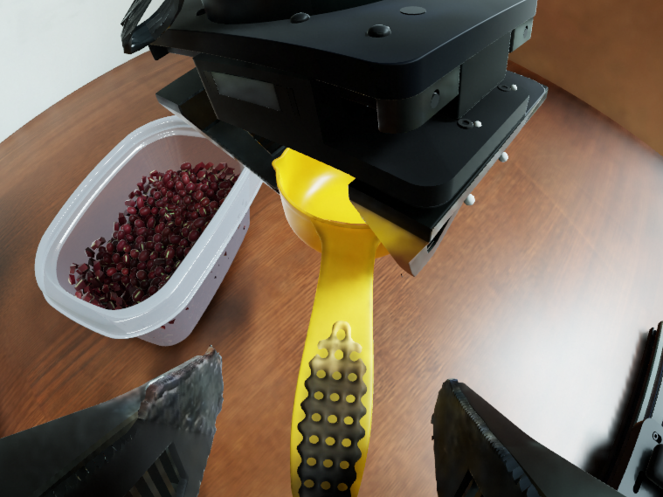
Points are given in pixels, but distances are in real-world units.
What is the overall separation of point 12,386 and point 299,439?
262mm

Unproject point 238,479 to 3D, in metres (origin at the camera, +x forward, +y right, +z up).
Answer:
(0.181, -0.055, -0.130)

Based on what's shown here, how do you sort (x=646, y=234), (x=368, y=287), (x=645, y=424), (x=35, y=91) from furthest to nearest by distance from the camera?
(x=35, y=91) > (x=646, y=234) > (x=645, y=424) > (x=368, y=287)

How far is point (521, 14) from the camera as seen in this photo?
67mm

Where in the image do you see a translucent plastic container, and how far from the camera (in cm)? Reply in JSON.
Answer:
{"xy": [87, 220], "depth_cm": 21.5}

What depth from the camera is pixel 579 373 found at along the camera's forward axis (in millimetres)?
220

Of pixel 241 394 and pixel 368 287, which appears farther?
pixel 241 394

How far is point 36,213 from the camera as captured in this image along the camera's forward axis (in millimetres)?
297

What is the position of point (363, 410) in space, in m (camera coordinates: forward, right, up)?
(0.094, 0.009, -0.044)

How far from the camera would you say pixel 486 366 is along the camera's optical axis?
0.739 feet

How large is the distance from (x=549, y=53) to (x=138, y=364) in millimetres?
646

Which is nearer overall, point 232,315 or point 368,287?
point 368,287

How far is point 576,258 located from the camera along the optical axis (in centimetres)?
28.1

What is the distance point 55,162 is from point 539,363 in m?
0.507

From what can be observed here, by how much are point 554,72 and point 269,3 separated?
0.591 m

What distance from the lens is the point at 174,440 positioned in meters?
0.066

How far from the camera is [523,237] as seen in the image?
0.292 metres

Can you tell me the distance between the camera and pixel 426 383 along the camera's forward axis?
219 mm

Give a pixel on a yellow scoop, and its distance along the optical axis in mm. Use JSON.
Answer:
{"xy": [348, 398], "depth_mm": 97}
